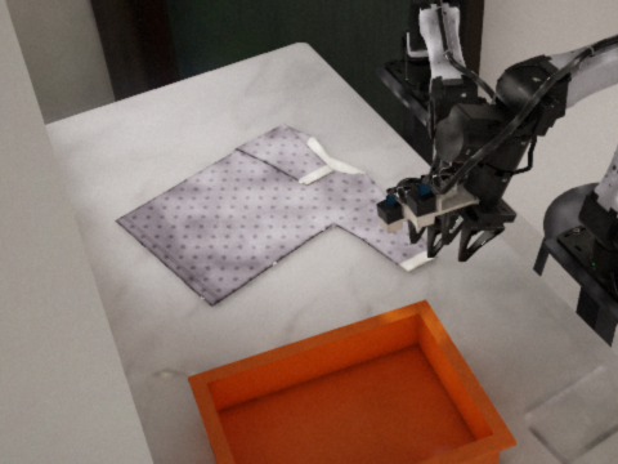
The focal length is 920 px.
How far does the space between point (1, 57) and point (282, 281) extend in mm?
1017

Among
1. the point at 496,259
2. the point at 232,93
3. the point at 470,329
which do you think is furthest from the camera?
the point at 232,93

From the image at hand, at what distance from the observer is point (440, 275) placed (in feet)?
5.05

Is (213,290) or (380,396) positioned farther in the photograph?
(213,290)

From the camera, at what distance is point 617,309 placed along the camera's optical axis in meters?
1.45

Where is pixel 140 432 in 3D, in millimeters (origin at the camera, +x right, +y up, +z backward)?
(-152, -181, -836)

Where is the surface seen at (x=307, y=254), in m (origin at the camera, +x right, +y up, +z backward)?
(-0.003, -0.039, -1.596)

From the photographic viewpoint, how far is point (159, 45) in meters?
2.36

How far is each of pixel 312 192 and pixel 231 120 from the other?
11.69 inches

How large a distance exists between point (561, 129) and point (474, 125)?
1.98 m

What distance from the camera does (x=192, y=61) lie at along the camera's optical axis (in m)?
2.44

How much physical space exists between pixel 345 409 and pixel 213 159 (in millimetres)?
657

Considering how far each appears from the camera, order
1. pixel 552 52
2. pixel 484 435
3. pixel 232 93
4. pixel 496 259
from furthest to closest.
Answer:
1. pixel 552 52
2. pixel 232 93
3. pixel 496 259
4. pixel 484 435

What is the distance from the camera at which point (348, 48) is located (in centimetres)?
265.0

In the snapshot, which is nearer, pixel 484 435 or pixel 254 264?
pixel 484 435

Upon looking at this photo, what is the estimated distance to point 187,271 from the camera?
5.176 feet

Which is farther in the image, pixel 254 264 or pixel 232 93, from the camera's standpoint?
pixel 232 93

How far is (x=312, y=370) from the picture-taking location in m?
1.38

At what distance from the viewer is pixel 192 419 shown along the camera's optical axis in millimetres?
1359

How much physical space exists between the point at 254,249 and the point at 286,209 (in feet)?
0.38

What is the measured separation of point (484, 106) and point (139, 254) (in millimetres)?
716

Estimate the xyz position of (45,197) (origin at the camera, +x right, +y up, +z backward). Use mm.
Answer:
(-181, 23, -638)

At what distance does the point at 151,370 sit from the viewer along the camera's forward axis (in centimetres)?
143.1
